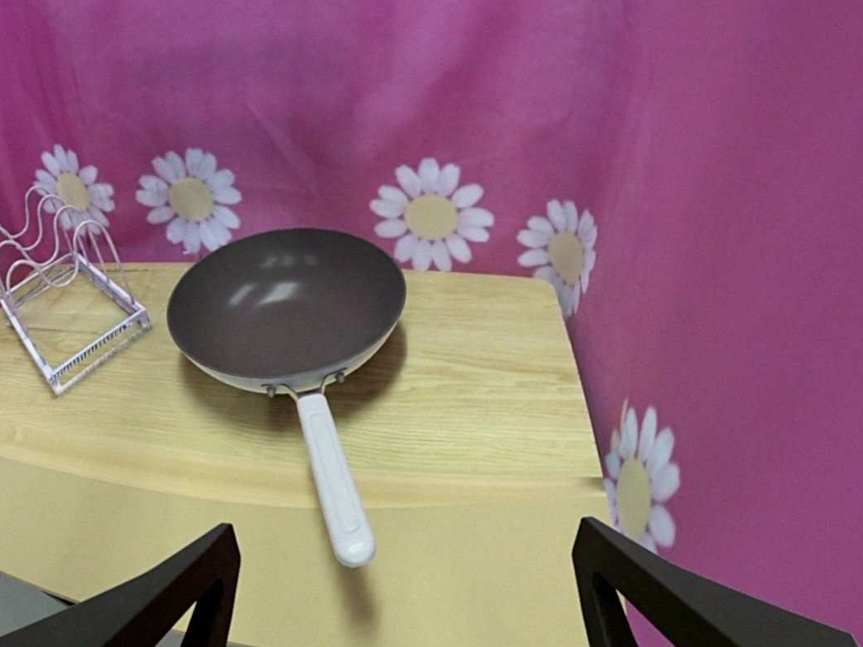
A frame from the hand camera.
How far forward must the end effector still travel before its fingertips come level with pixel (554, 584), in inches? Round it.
9
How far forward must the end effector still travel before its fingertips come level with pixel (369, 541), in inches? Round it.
7
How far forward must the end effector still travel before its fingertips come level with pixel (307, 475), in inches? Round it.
14
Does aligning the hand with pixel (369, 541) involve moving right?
no
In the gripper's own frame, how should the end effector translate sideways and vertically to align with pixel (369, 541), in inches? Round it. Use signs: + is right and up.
(-1, -6)
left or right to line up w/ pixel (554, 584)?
right
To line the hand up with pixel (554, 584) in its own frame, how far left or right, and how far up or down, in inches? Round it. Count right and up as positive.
(6, -12)
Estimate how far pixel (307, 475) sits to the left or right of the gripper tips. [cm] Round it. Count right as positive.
-10
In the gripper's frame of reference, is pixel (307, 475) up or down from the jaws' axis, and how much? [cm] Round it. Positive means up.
-24
